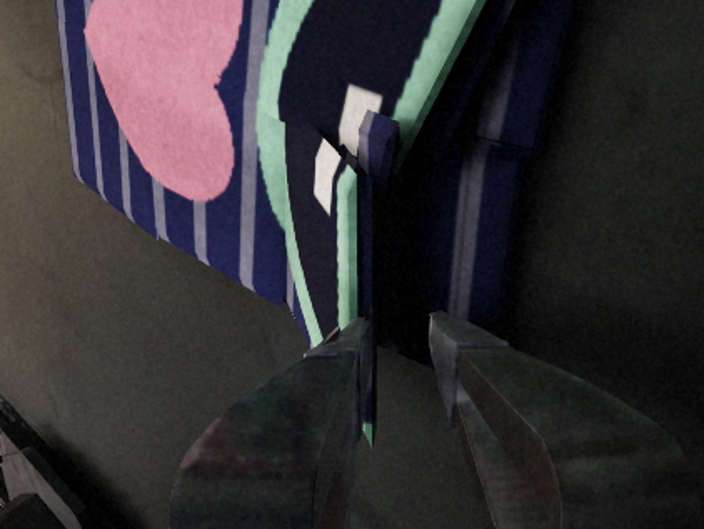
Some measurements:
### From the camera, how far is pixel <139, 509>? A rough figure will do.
44 centimeters.

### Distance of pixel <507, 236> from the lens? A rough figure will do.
15 centimeters.

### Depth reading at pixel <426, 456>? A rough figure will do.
22 centimeters.

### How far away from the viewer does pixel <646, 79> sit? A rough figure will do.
12 centimeters.

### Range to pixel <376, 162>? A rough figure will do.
13 centimeters.

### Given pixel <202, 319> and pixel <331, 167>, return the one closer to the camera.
Pixel <331, 167>.

